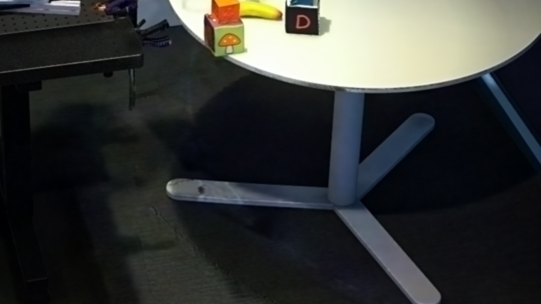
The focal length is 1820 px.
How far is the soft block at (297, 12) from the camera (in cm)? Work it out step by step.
Physical size ~ 8.4 cm
Edges: (284, 12), (319, 13)
Size in the image = sqrt((319 - 284)**2 + (13 - 12)**2) = 35 px
Depth = focal length * physical size / size in the image = 1820 * 8.4 / 35 = 436.8 cm
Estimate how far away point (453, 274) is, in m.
4.844
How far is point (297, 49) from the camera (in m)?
4.395
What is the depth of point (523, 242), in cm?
495.5
